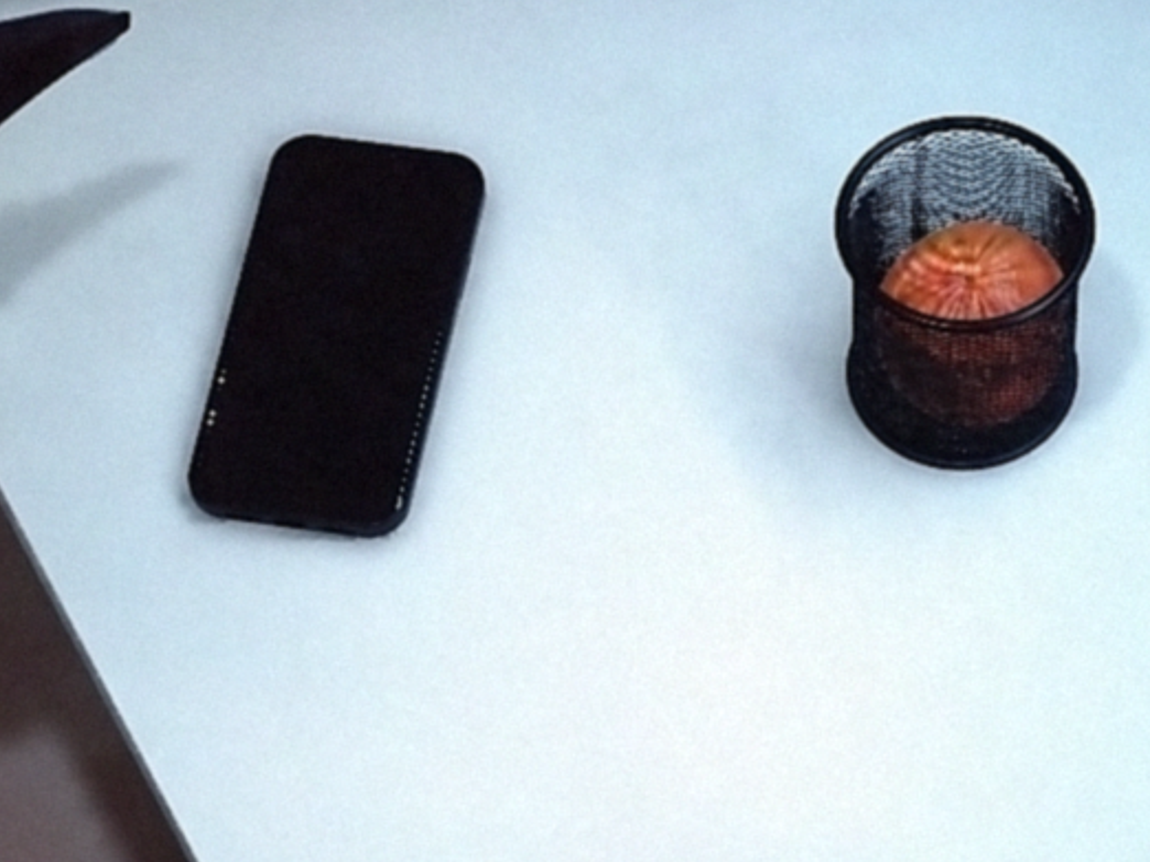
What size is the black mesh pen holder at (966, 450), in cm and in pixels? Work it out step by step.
Real size: about 13.0 cm
Opposite edges: (966, 116), (966, 471)
Size in pixels = 471 - 116 = 355 px
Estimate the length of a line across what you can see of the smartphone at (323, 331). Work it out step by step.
Real size: about 8.3 cm
Opposite edges: (231, 309), (444, 361)
Size in pixels = sqrt((444 - 231)^2 + (361 - 309)^2) = 219 px
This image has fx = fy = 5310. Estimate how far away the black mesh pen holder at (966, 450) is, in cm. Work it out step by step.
Depth = focal length * real size / size in pixels = 5310 * 13.0 / 355 = 194.5 cm
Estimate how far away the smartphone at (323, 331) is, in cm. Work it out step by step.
Depth = focal length * real size / size in pixels = 5310 * 8.3 / 219 = 201.2 cm
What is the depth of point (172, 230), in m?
1.98
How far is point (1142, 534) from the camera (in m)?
1.90
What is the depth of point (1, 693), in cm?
274.8
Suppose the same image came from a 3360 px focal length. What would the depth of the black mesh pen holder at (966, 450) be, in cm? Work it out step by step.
Depth = focal length * real size / size in pixels = 3360 * 13.0 / 355 = 123.0 cm
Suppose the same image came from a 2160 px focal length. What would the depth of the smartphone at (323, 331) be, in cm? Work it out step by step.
Depth = focal length * real size / size in pixels = 2160 * 8.3 / 219 = 81.9 cm
